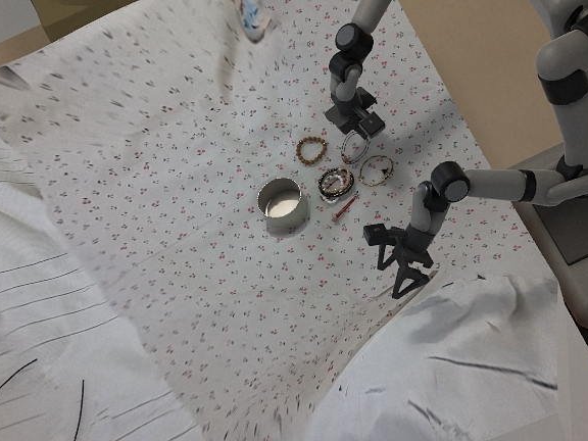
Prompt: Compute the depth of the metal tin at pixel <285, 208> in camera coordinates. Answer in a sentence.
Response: The metal tin at pixel <285, 208> lies at roughly 15ft from the camera.

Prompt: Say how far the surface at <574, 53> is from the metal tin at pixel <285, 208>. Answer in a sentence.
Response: The direct distance between the surface at <574, 53> and the metal tin at pixel <285, 208> works out to 3ft.

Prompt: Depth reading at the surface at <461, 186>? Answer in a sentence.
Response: The depth of the surface at <461, 186> is 13ft.

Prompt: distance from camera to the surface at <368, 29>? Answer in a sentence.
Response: In camera coordinates, the surface at <368, 29> has a depth of 14ft.

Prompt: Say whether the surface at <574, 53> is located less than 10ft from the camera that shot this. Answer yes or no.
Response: No.

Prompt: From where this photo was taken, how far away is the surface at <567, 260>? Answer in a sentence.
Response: The camera sees the surface at <567, 260> at a depth of 15ft.

